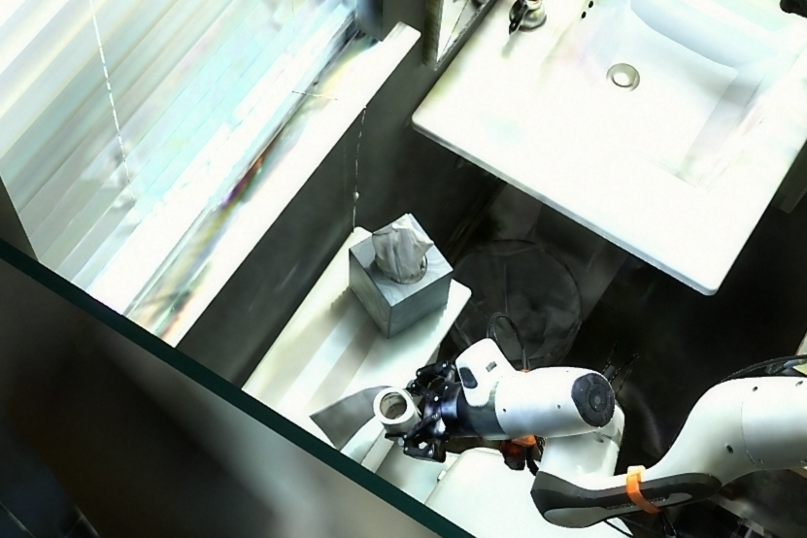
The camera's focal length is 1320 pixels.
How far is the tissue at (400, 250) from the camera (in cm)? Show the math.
Physical size: about 8.4 cm
Edges: (377, 264), (425, 236)
Size in pixels = sqrt((425 - 377)^2 + (264 - 236)^2) = 56 px
Distance = focal length * physical size / size in pixels = 1320 * 8.4 / 56 = 198.0 cm
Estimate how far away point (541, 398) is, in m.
1.64
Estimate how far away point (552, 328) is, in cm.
268.1
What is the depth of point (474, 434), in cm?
174.7
